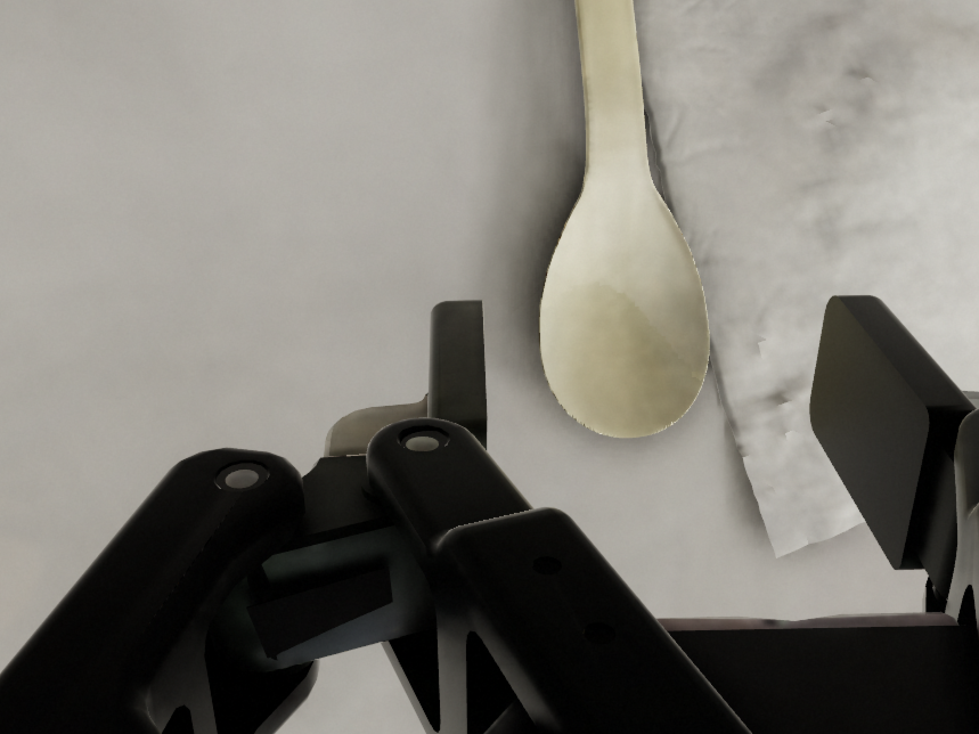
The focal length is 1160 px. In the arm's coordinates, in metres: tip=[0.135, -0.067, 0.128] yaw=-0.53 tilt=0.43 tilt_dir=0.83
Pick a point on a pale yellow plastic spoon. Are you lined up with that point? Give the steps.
Pale yellow plastic spoon: pixel (623, 314)
Where the gripper would land: (558, 342)
Gap right in the picture: about 0.015 m
Gap up in the picture: about 0.006 m
Picture right, in the arm's axes = (cos(yaw), sin(yaw)) = (cos(-0.53), sin(-0.53)) = (0.863, -0.506)
Picture up, in the arm's axes = (-sin(yaw), cos(yaw)) = (0.506, 0.863)
Move = gap right * picture right + gap up * picture up = 0.015 * (0.863, -0.506) + 0.006 * (0.506, 0.863) = (0.016, -0.002) m
Goal = tip + move = (0.135, -0.067) + (0.016, -0.002) = (0.151, -0.069) m
Length of the move = sqrt(0.016^2 + (-0.002)^2) = 0.016 m
Lined up (within 0.02 m)? 0.016 < 0.02, so yes
